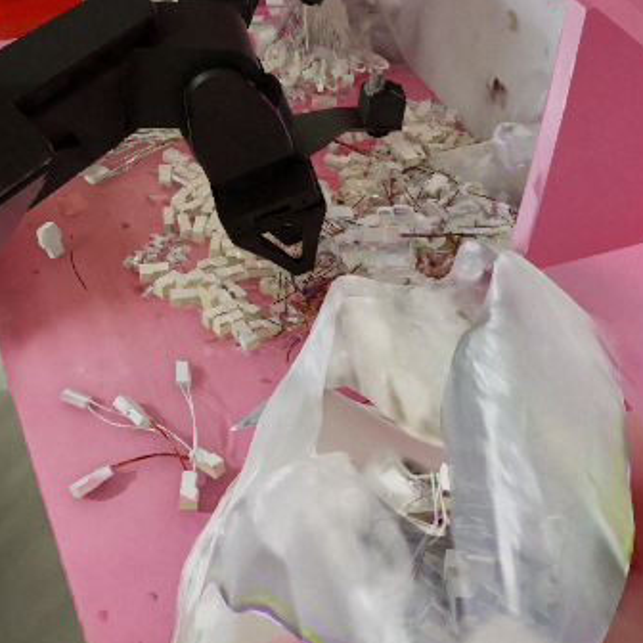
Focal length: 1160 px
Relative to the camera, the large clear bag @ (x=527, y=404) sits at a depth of 578 mm.
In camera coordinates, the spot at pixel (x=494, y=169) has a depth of 1003 mm.
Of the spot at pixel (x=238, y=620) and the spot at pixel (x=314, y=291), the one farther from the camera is the spot at pixel (x=314, y=291).
